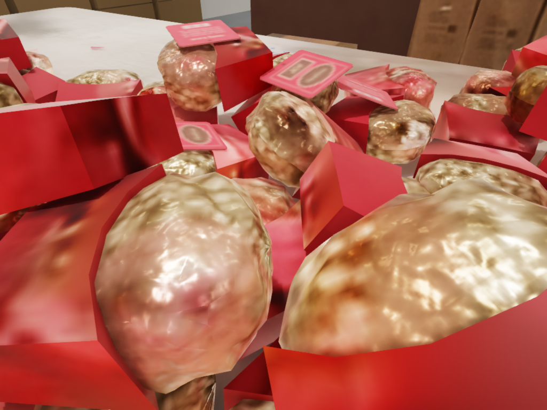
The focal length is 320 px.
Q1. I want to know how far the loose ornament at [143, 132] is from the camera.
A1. ~5.2 inches

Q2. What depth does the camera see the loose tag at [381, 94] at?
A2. ~10.7 inches

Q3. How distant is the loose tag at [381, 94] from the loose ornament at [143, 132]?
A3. ~8.3 inches

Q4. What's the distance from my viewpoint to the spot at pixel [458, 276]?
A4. ~2.5 inches

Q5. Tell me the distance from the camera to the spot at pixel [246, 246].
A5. ~3.4 inches

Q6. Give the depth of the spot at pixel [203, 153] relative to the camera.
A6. ~8.1 inches

